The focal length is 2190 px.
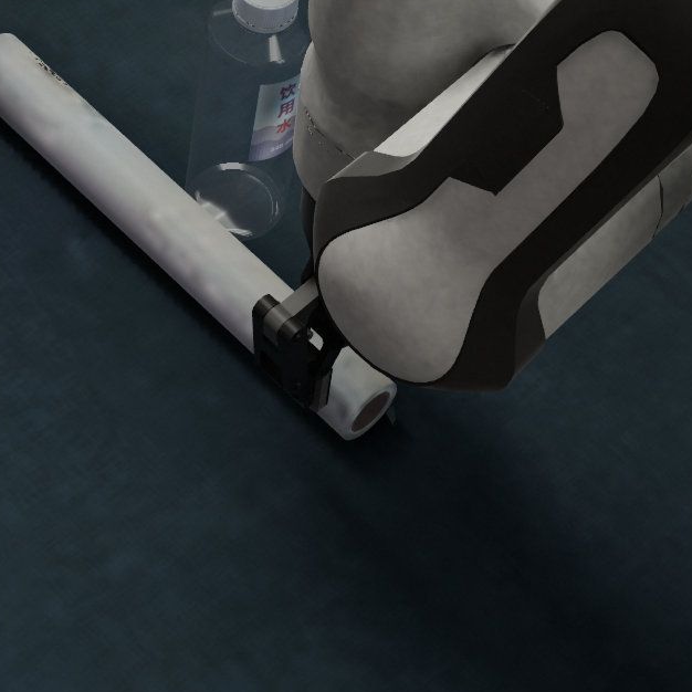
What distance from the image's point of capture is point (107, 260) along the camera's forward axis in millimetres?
1184

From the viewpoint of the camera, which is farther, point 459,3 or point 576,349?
point 576,349

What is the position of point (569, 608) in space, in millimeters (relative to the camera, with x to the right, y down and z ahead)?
(112, 132, 1097)

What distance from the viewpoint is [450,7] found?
0.820 meters

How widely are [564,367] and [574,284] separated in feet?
1.241

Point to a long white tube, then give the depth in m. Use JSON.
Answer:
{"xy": [129, 191], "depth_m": 1.164}

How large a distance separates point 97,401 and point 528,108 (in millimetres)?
490

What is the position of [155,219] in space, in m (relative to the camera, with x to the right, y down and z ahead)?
(-0.101, -0.067, 1.157)

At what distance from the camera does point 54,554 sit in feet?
3.566

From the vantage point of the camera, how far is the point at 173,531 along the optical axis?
110.0 centimetres

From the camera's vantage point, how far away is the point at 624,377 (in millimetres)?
1174

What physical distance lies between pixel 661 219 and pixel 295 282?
0.384m

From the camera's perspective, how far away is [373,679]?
106.7 cm

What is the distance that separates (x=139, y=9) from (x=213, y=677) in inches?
16.69

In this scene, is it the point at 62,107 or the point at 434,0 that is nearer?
the point at 434,0

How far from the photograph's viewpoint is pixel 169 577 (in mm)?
1086

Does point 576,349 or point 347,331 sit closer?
point 347,331

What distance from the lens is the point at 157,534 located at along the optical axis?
1.098m
